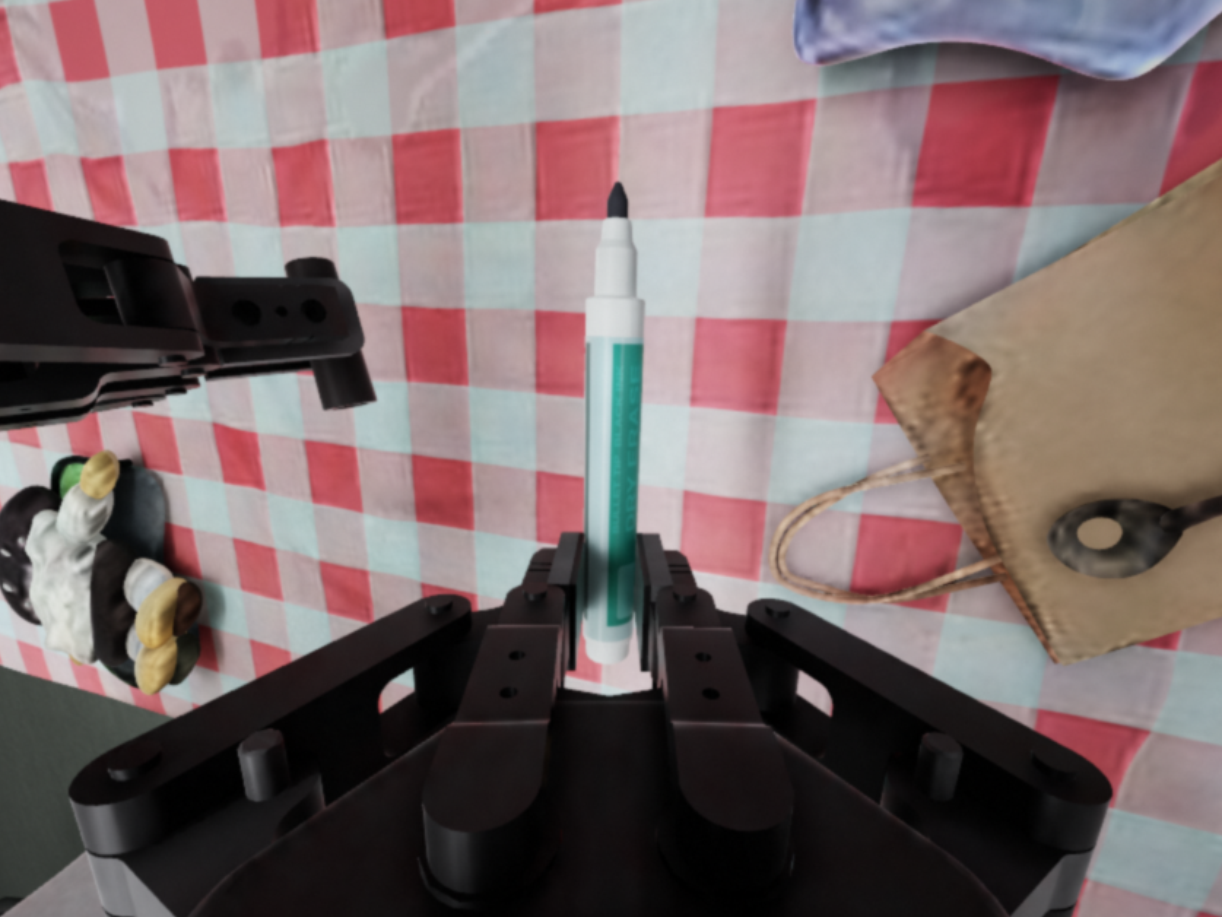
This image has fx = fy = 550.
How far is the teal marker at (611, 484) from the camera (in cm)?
14.3
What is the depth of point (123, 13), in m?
0.309
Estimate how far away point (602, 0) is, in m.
0.227
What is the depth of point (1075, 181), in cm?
19.2
